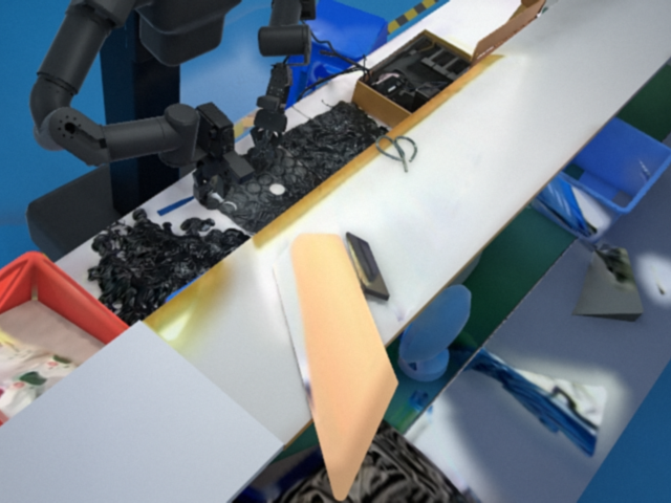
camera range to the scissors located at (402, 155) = 172 cm
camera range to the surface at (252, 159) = 211 cm
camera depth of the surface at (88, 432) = 125 cm
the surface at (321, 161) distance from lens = 218 cm
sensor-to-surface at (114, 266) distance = 187 cm
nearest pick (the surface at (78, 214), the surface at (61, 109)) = The surface at (61, 109)
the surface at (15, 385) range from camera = 157 cm
